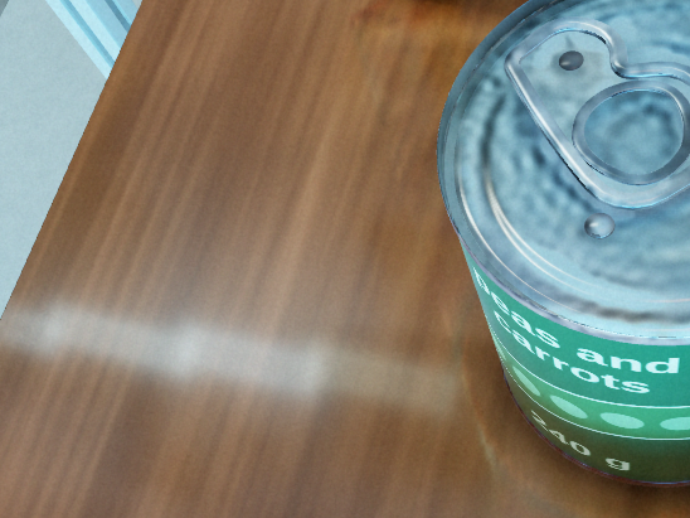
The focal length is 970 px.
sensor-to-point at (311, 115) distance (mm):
267
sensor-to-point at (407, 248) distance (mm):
241
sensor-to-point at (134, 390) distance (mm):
243
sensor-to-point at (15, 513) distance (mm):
236
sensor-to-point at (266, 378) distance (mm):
235
